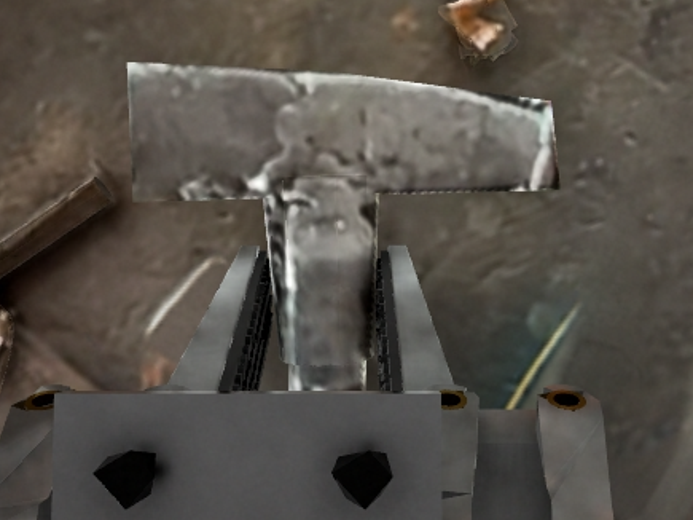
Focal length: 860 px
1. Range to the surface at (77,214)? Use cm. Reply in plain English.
The surface at (77,214) is at a depth of 23.8 cm.
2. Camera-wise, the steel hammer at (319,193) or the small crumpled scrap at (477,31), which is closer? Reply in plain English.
Of the steel hammer at (319,193) and the small crumpled scrap at (477,31), the shallower in depth is the steel hammer.
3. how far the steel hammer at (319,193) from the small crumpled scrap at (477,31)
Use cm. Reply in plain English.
The actual distance between the steel hammer at (319,193) and the small crumpled scrap at (477,31) is close to 7.8 cm.
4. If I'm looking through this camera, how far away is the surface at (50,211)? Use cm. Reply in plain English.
The surface at (50,211) sits 23.8 cm from the camera.
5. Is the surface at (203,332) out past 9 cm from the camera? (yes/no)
Yes.
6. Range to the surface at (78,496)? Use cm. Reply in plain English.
The range from the camera to the surface at (78,496) is 6.0 cm.
